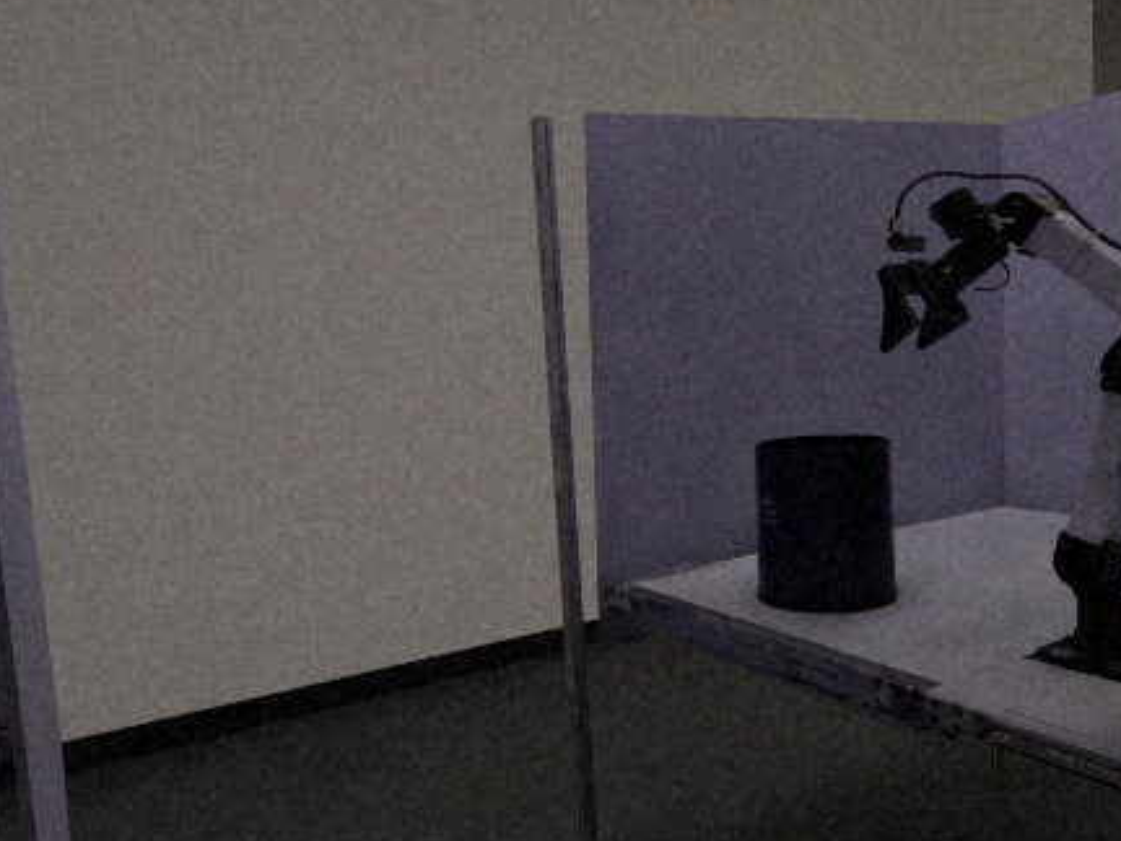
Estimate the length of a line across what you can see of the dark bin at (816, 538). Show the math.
True span: about 21.3 cm
Opposite edges: (758, 526), (892, 522)
Span in the image = sqrt((892 - 758)^2 + (526 - 522)^2) = 134 px
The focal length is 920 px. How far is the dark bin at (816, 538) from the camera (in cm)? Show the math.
Depth = focal length * true span / span in the image = 920 * 21.3 / 134 = 146.2 cm
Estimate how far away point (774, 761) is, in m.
2.665
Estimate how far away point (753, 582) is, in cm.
168.6
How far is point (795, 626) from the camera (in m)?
1.404
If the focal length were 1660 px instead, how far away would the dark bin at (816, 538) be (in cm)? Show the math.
Depth = focal length * true span / span in the image = 1660 * 21.3 / 134 = 263.9 cm
